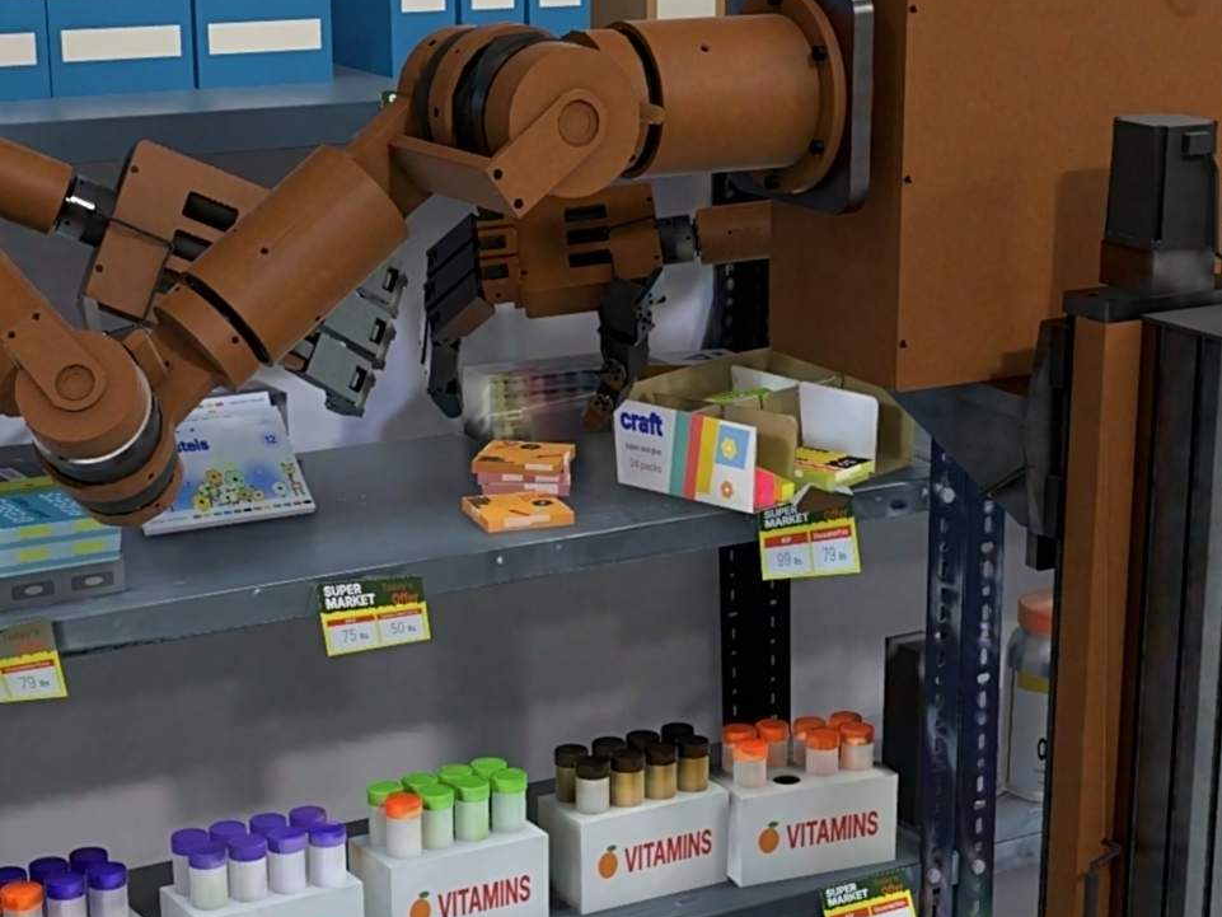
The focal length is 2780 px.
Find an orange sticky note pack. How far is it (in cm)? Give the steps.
Position in the image: (530, 455)
Edges: (478, 456), (570, 461)
Span in pixels = √((570 − 478)² + (461 − 456)²) = 92 px
Real span ≈ 8.5 cm
Distance = focal length × real span / span in pixels = 2780 × 8.5 / 92 = 256.8 cm
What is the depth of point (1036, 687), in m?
2.846
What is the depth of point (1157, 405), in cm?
187.0
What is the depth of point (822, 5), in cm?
185.2
